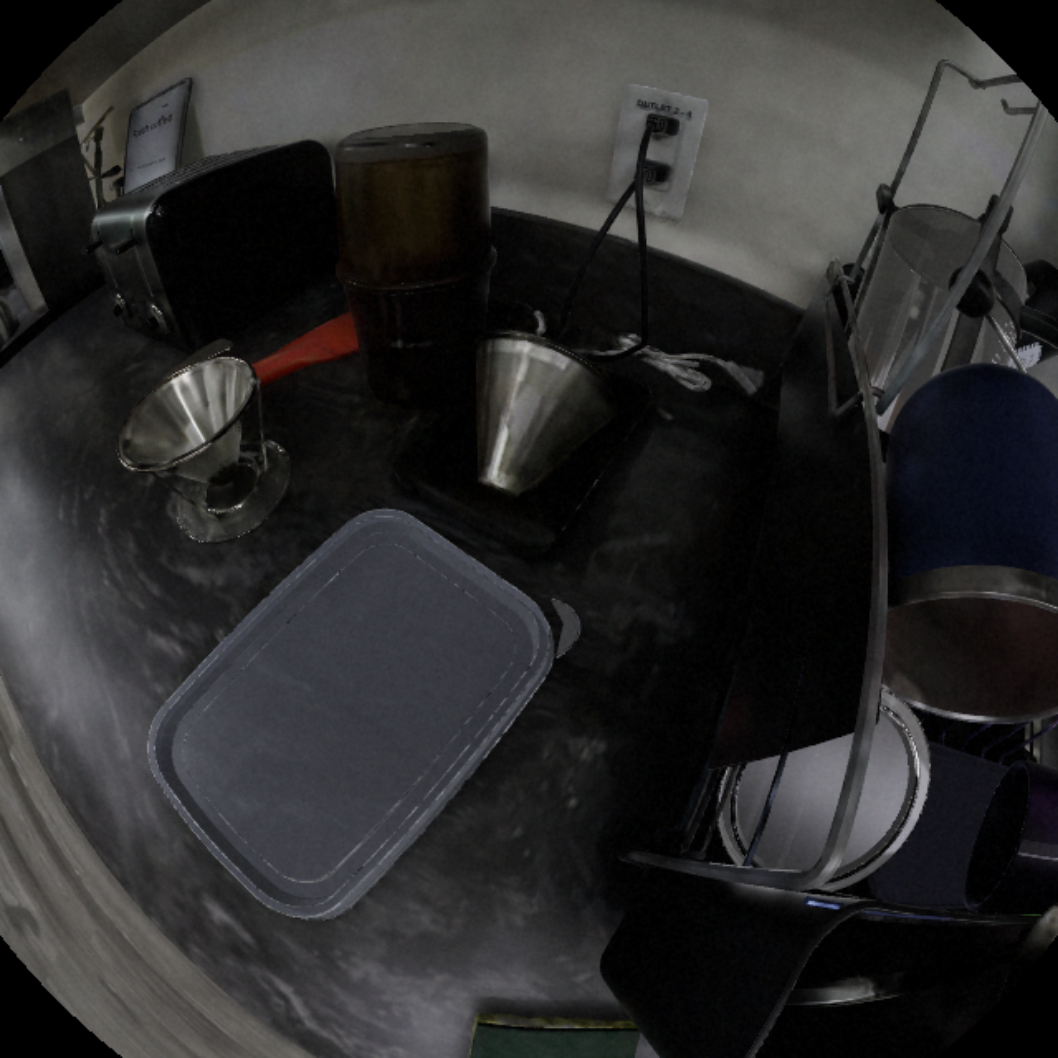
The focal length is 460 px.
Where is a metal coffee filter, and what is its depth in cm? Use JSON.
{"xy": [549, 395], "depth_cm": 25.7}
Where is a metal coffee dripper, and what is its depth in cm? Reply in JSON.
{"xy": [197, 432], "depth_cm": 26.6}
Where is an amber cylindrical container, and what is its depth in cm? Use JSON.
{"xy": [435, 212], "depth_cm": 21.9}
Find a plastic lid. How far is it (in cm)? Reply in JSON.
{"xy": [290, 789], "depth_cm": 18.6}
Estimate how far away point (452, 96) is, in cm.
30.5
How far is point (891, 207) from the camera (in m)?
0.16
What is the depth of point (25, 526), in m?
0.25
